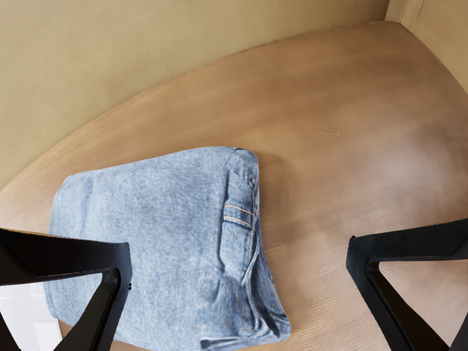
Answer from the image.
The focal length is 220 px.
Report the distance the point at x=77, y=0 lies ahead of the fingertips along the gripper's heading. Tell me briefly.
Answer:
8.1cm.
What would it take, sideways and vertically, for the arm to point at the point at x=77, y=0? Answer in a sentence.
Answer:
That's 15.2cm left and 20.7cm up.
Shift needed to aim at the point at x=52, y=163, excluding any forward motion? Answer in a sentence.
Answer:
Shift it 28.7cm left and 4.1cm up.
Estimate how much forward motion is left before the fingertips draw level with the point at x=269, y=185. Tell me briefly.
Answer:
Close to 12.3cm.
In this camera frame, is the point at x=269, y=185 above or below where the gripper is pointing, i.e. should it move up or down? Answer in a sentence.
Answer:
Move up in the image.
